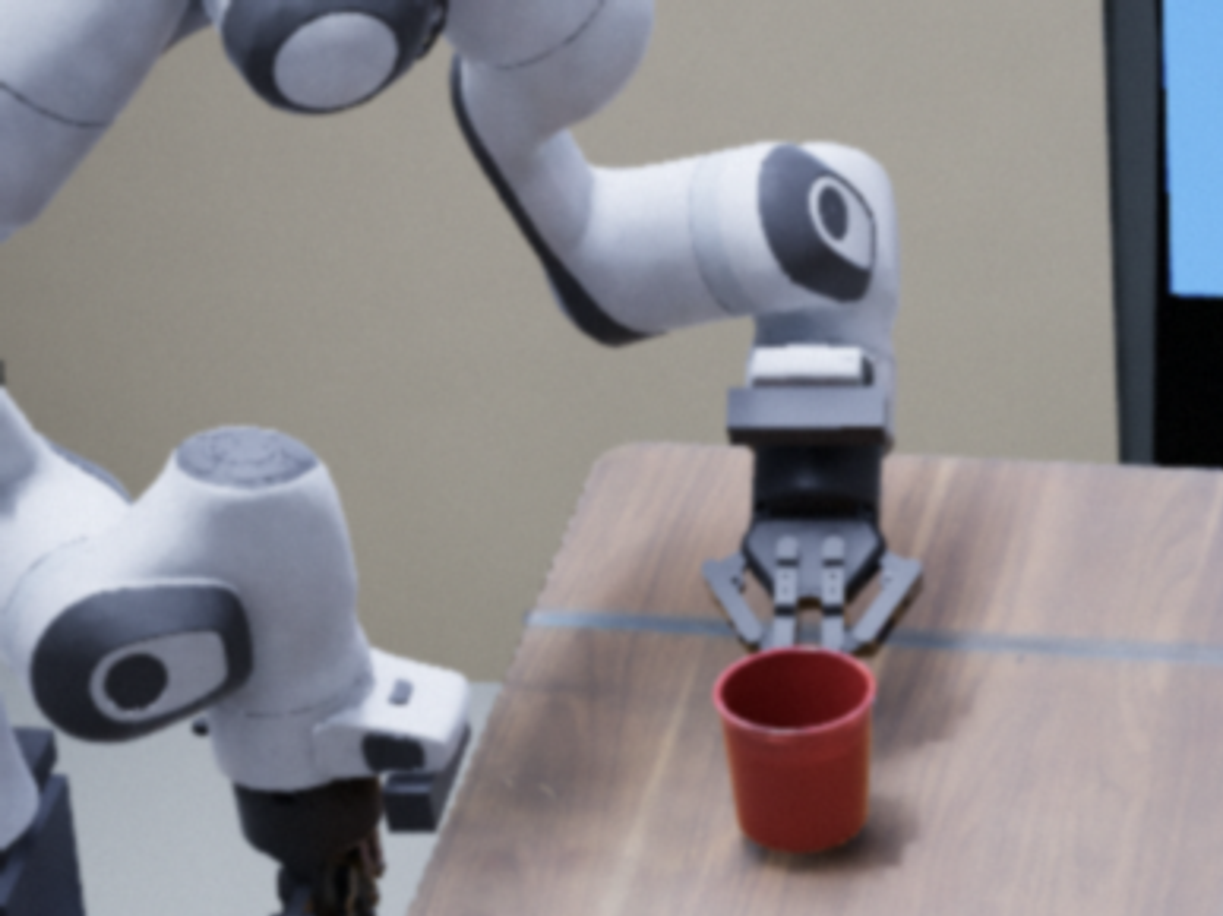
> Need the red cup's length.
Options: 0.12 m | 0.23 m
0.12 m
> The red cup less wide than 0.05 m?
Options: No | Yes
No
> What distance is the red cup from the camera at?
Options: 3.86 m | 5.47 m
3.86 m
